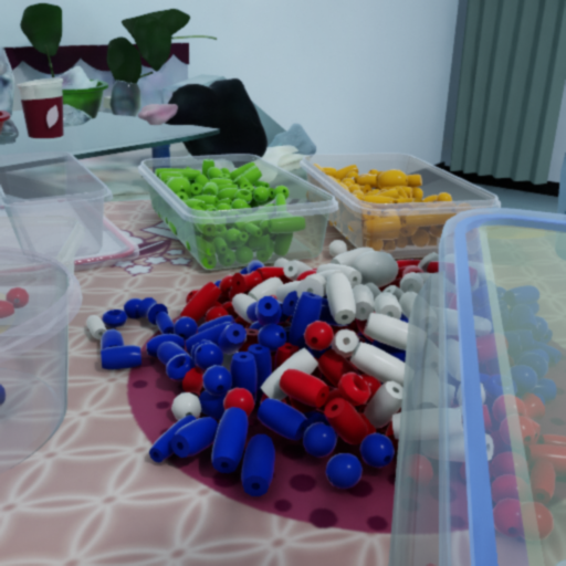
Q: Work out how far the plant @ (153,43) is from the camera's viewpoint.
A: 1.46 m
Q: I'd like the distance from the camera to point (80,53).
A: 1.49 m
Q: i need the depth for point (149,404)
A: 0.36 m
Q: What is the distance between the camera and point (249,60)?
A: 2.03 m
Q: Tell me the distance from the viewpoint to point (142,12).
A: 1.66 m
